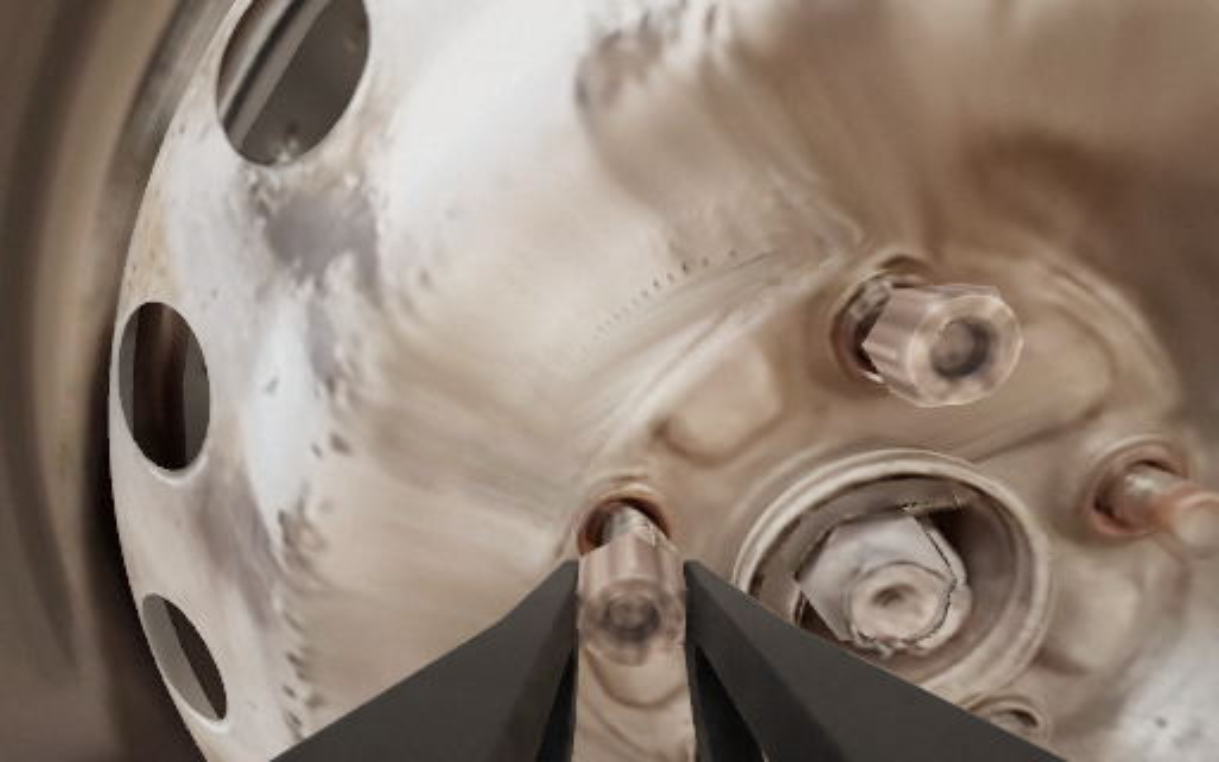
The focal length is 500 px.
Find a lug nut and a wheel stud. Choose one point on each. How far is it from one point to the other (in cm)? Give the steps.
Lug nut: pixel (634, 634), depth: about 9.0 cm
Wheel stud: pixel (1151, 498), depth: about 10.5 cm
Gap across the image: about 11.2 cm
Depth gap = 10.5 - 9.0 = 1.5 cm
Total distance = sqrt(gap across the image^2 + depth gap^2) = sqrt(11.2^2 + 1.5^2) = 11.3 cm
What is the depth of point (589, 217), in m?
0.071
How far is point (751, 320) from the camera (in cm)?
10.3
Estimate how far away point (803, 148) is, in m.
0.075
